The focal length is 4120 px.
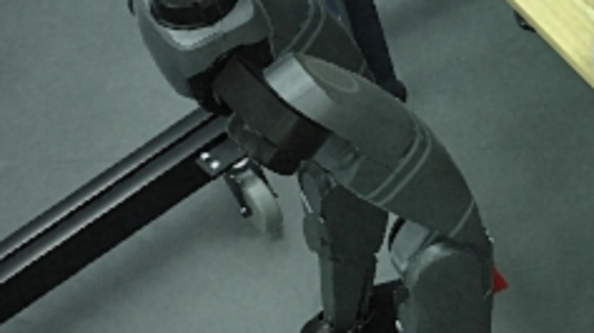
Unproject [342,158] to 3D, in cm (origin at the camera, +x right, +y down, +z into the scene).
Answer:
(4.6, -0.8, 423.0)

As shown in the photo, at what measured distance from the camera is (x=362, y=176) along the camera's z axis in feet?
13.90

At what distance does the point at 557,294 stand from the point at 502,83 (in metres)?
0.37

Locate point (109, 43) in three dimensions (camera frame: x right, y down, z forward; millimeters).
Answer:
(-241, -158, 5304)

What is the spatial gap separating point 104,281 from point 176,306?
0.11 m

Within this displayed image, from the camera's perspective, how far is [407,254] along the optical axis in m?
4.38

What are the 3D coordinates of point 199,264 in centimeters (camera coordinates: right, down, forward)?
(-11.8, 11.8, 498.6)

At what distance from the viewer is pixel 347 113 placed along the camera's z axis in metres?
4.17

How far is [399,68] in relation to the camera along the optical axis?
16.896 ft

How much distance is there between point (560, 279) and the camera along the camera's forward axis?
4835mm

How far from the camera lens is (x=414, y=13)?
5215 mm

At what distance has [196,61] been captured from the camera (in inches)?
164.21

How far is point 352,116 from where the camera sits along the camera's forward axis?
417.8cm

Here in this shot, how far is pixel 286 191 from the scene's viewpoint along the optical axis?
504.1 centimetres
